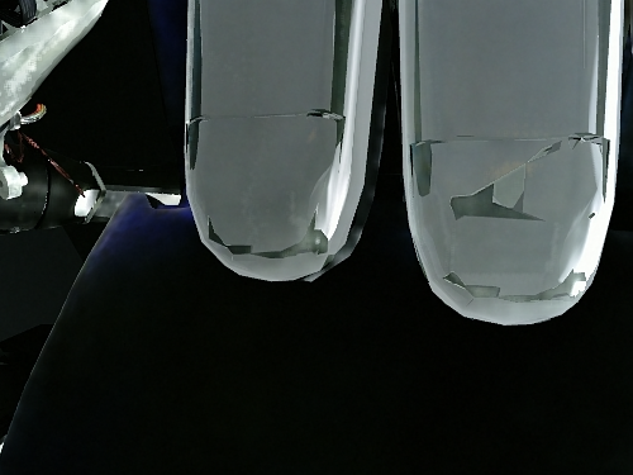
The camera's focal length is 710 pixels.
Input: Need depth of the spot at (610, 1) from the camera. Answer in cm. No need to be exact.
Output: That's 5 cm.
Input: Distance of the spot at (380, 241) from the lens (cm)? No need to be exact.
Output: Maybe 9 cm.
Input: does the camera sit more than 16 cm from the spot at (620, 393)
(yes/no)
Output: No.
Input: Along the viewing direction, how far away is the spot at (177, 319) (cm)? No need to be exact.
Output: Roughly 8 cm from the viewpoint.
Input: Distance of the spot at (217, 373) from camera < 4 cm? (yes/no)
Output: No.
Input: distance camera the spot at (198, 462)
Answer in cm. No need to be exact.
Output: Close to 7 cm.
